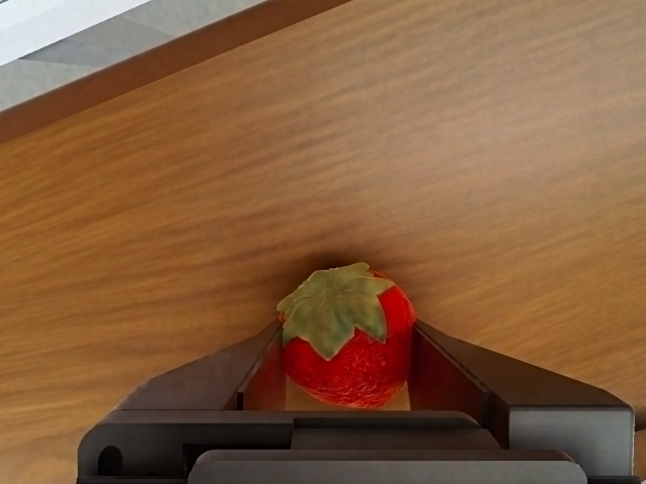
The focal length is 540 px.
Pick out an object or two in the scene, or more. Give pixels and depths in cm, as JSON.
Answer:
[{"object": "red toy strawberry", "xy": [349, 323], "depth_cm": 13.8}]

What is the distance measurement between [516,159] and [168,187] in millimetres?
107

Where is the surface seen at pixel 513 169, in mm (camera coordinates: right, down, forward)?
(58, -22, 164)

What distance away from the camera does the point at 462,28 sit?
0.500ft

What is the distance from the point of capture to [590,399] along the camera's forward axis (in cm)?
8.8

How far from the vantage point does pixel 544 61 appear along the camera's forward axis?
155mm

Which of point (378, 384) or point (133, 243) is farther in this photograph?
point (133, 243)

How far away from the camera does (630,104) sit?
0.520 ft

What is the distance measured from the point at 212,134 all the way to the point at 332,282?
0.188ft

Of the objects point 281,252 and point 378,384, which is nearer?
point 378,384

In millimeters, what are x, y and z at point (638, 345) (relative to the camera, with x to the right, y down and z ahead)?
(106, 35, 180)

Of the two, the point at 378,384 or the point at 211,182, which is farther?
the point at 211,182

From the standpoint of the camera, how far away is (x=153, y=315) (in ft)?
0.578

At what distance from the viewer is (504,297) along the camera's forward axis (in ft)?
0.574

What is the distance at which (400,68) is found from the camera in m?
0.155

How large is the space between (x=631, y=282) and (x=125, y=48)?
51.4 cm

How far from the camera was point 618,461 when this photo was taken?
0.085 metres

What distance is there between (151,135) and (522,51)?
0.365 feet
